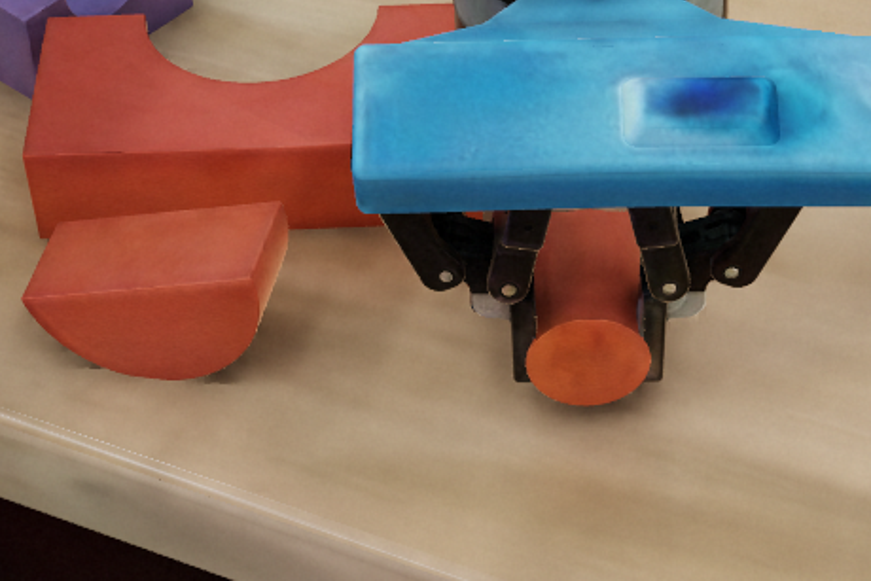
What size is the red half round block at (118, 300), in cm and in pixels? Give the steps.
Physical span: about 8.0 cm
Edge pixels: (26, 310), (272, 286)
Apparent span = sqrt((272 - 26)^2 + (310 - 286)^2) = 247 px
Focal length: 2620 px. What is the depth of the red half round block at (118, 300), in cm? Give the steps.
Depth = focal length * physical span / apparent span = 2620 * 8.0 / 247 = 84.9 cm
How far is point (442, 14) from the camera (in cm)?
90.2
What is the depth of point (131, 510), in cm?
81.2
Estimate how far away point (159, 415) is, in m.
0.814
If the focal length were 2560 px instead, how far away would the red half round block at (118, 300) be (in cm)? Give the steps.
Depth = focal length * physical span / apparent span = 2560 * 8.0 / 247 = 82.9 cm
